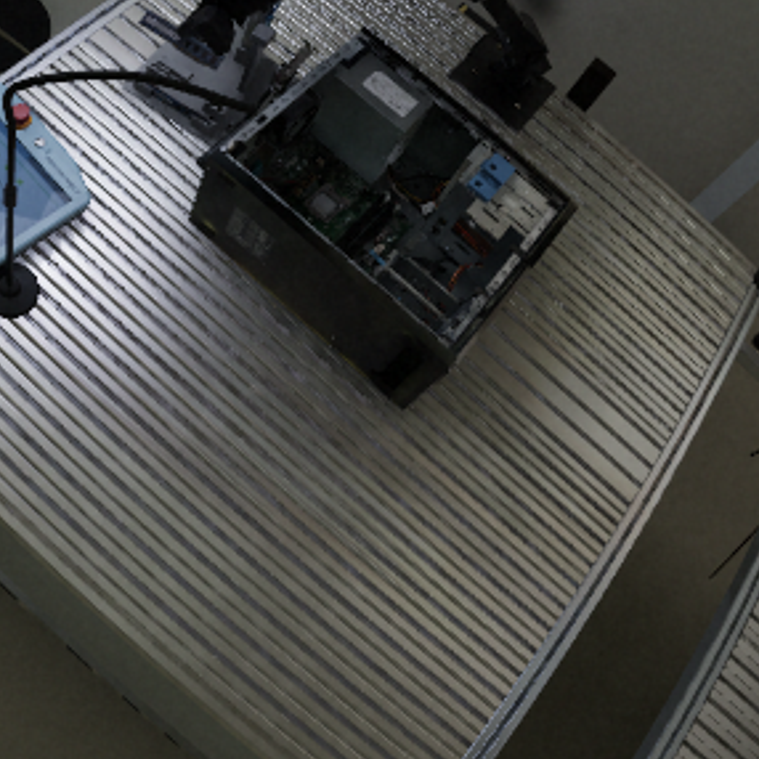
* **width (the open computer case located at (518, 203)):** 0.4 m
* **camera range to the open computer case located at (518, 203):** 1.4 m
